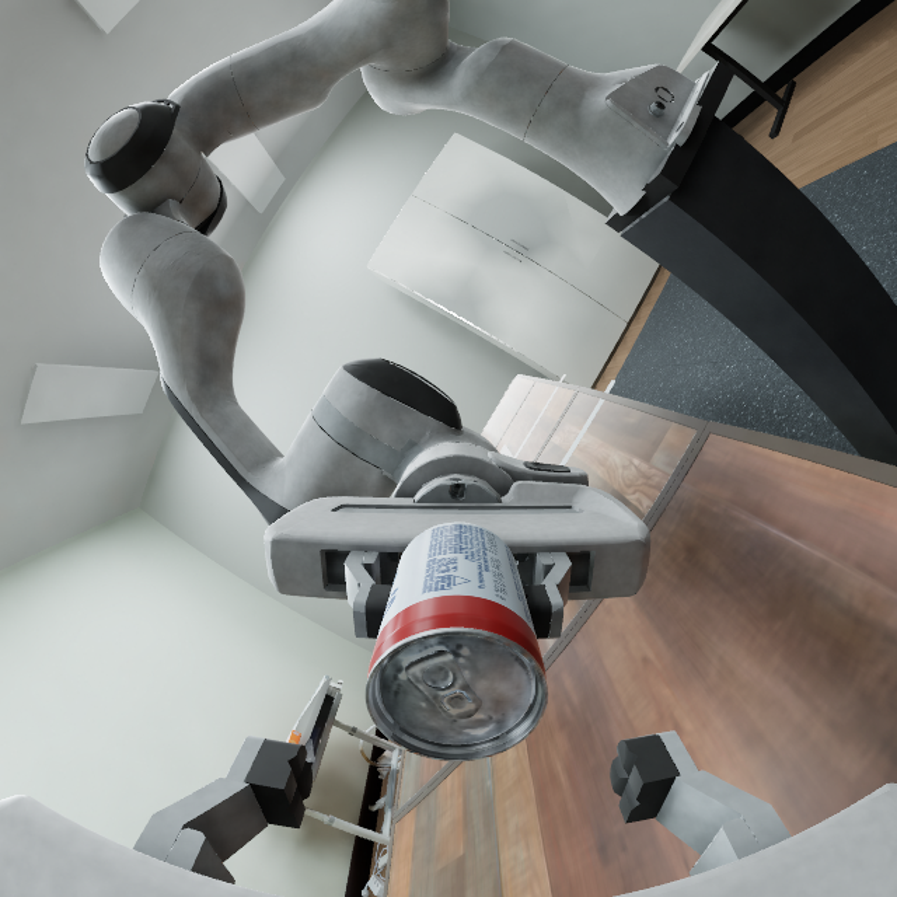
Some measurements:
Teleop check — nudging the hand 9.5 centimeters forward, would it still be short of the spot at pixel (x=666, y=621)?
Answer: yes
fingertips to the spot at pixel (x=732, y=459), full move in tool frame pls
Use centimetres.
Answer: 21.2 centimeters to the right, 3.3 centimeters up and 21.3 centimeters forward.
which way to nudge the arm for the spot at pixel (x=666, y=621), left or right
Answer: Right, judging by the image.
Find the left/right offset of the spot at pixel (x=604, y=596) relative to the tips of the gripper. Use centimetres.
Answer: Roughly 7.6 centimeters to the right.
